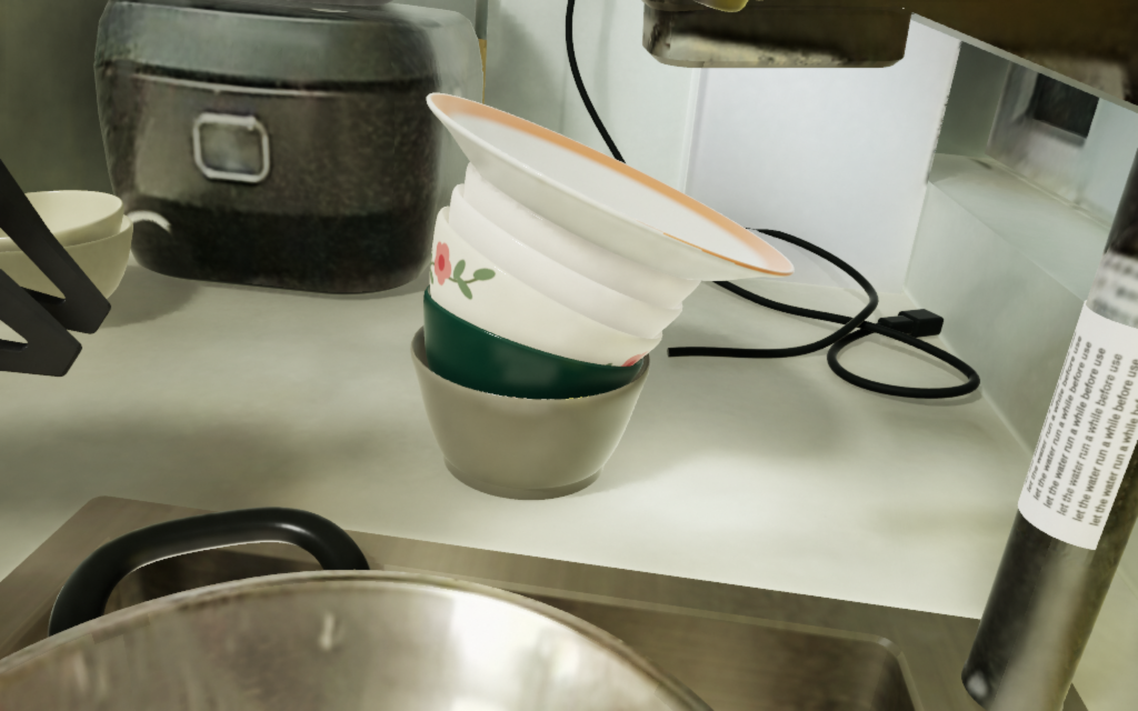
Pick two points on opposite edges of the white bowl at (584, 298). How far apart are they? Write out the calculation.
Actual size ≈ 11.7 cm
Edge pixels: (450, 210), (665, 327)
Size in pixels = √((665 - 450)² + (327 - 210)²) = 245 px
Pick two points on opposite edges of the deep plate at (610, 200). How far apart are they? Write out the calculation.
Actual size ≈ 15.5 cm
Edge pixels: (436, 117), (756, 277)
Size in pixels = √((756 - 436)² + (277 - 117)²) = 358 px
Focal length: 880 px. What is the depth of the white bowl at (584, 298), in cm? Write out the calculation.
Depth = focal length × actual size / size in pixels = 880 × 11.7 / 245 = 42.0 cm
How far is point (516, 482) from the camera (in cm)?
44.1
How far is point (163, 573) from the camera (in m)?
0.407
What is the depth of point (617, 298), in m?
0.395
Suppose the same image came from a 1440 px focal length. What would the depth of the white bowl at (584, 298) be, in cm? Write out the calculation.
Depth = focal length × actual size / size in pixels = 1440 × 11.7 / 245 = 68.8 cm
